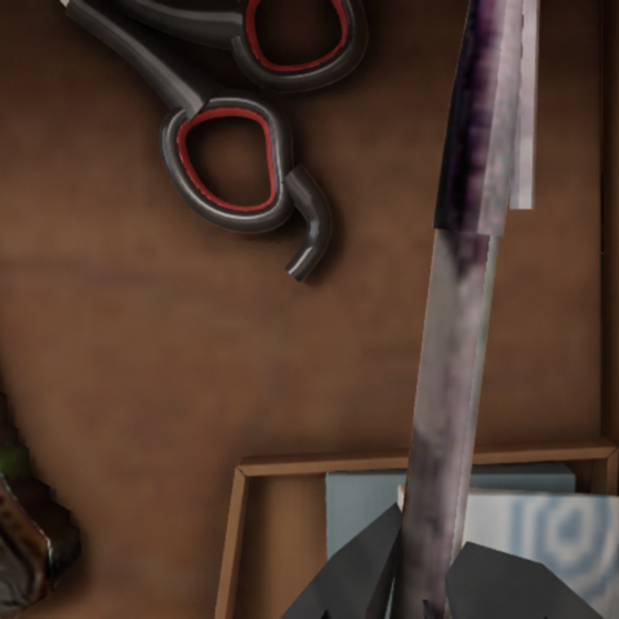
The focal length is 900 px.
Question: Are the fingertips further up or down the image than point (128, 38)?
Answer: down

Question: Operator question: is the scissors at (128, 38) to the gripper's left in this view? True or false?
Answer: true

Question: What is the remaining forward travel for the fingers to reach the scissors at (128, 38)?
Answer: 5.7 in

